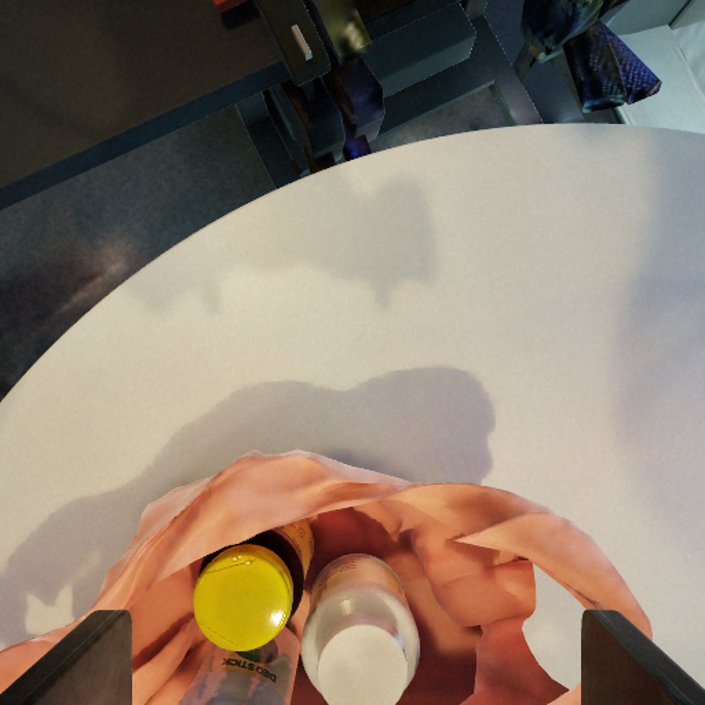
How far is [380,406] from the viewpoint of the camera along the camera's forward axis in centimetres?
36.4

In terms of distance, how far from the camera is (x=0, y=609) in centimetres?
35.1

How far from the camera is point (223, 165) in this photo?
1.474 m

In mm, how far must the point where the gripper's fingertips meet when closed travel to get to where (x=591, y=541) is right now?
120

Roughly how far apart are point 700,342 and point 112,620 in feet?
1.229

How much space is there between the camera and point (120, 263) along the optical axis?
1452 mm

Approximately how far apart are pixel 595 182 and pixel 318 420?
0.228 metres

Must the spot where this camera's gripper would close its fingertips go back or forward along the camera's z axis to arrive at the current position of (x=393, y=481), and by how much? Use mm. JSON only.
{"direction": "forward", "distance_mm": 143}

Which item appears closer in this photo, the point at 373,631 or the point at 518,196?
the point at 373,631

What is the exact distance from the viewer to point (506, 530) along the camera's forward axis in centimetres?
21.2

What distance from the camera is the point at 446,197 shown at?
0.376m

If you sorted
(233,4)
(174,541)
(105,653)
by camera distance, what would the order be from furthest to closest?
(233,4), (174,541), (105,653)

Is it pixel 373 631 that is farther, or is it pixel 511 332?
pixel 511 332

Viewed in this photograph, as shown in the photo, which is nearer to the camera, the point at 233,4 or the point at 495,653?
the point at 495,653

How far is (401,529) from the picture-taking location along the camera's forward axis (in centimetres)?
34.0

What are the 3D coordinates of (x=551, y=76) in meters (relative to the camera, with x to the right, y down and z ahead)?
(0.493, -0.683, 1.492)

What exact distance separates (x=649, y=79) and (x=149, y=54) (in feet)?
1.234

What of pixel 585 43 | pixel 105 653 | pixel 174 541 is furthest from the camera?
pixel 585 43

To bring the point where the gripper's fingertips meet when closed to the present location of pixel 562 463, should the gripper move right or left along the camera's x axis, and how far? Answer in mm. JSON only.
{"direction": "right", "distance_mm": 126}

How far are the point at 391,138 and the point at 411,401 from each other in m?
1.248

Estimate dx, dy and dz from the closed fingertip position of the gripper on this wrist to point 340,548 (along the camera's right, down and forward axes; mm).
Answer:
(-7, 59, 236)

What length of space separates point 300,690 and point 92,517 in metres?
0.157

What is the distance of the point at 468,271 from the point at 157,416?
0.685 feet

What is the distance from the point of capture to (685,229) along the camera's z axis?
37.7cm

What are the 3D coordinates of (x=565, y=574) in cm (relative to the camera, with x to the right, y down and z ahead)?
(7.0, 7.3, 19.9)

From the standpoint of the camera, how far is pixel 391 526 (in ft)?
1.149

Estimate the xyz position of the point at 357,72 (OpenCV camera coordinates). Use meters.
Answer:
(0.003, -0.198, 0.425)
